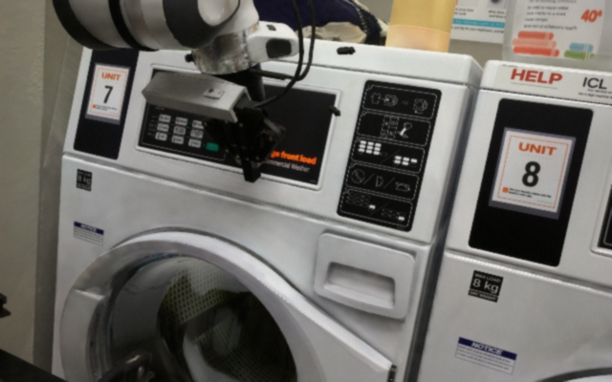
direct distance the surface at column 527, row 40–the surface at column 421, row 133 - 18.4 centimeters
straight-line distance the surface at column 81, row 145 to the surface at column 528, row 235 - 74.7 centimeters
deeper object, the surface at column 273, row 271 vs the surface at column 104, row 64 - the surface at column 104, row 64
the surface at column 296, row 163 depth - 74.4 centimeters
